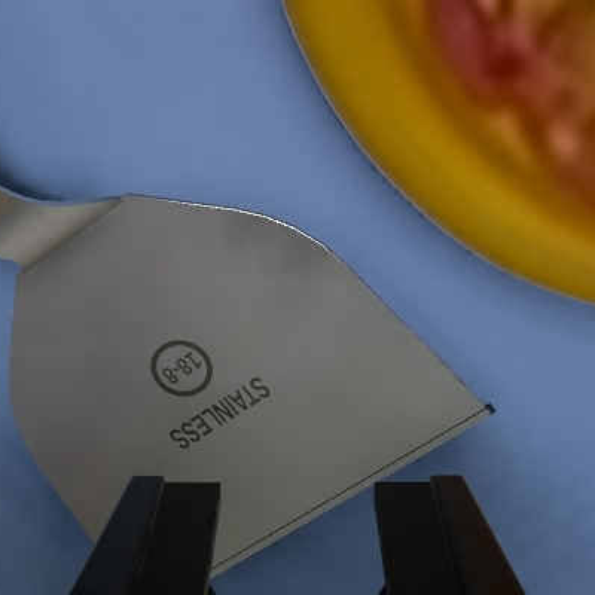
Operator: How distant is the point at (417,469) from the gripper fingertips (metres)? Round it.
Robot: roughly 0.09m
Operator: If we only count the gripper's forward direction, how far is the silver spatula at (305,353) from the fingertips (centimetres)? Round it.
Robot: 8cm or so.
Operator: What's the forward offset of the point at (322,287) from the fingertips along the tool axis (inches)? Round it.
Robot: Roughly 3in ahead of the tips.
